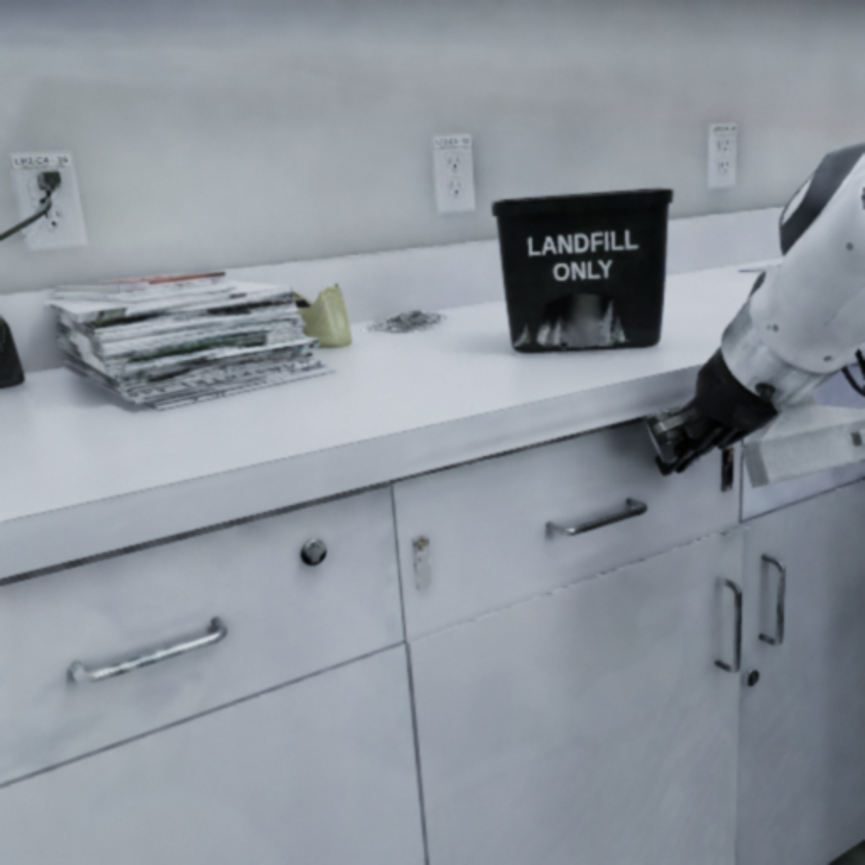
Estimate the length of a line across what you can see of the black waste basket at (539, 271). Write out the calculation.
Real span ≈ 17.0 cm
Opposite edges: (503, 278), (665, 266)
Span in pixels = √((665 − 503)² + (278 − 266)²) = 162 px
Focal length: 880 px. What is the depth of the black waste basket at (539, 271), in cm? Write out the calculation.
Distance = focal length × real span / span in pixels = 880 × 17.0 / 162 = 92.3 cm
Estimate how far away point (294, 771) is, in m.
0.732
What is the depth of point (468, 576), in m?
0.788
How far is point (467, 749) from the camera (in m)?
0.822
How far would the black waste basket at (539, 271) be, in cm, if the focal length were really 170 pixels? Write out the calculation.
Distance = focal length × real span / span in pixels = 170 × 17.0 / 162 = 17.8 cm
